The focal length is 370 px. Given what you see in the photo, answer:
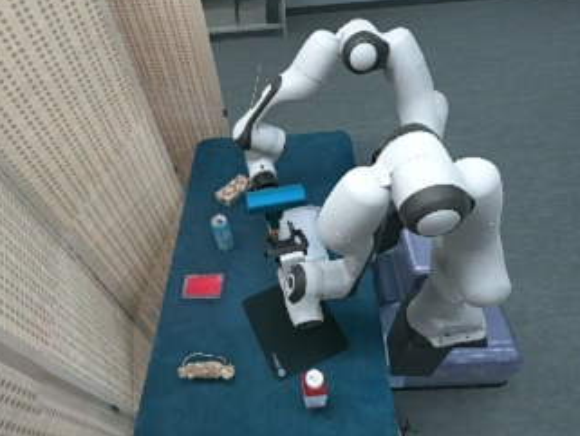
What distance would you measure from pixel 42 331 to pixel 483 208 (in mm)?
892

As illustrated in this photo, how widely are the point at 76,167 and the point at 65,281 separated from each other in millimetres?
328

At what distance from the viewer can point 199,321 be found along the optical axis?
1.184m

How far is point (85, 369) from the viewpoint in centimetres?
87.3

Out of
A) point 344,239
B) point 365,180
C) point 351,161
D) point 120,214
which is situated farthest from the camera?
point 351,161

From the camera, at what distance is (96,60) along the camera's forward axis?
1032 mm

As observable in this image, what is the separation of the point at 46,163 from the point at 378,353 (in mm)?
1064

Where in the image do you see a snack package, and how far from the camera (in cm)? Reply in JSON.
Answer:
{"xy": [243, 183], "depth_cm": 151.9}

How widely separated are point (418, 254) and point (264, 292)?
0.533 m

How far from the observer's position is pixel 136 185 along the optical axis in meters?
1.316

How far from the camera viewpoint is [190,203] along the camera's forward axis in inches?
59.71

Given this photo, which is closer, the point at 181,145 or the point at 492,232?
the point at 492,232

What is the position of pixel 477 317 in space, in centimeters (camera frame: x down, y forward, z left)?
(28.2, 105.7, -52.9)

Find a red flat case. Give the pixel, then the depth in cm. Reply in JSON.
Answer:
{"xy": [196, 290], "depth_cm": 124.4}

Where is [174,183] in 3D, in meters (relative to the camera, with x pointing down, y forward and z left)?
(-0.135, 1.502, 0.464)

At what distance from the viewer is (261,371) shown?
107.3 cm

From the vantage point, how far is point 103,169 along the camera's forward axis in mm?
1164

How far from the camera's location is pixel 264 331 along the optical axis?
1148mm

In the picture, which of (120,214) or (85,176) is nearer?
(85,176)
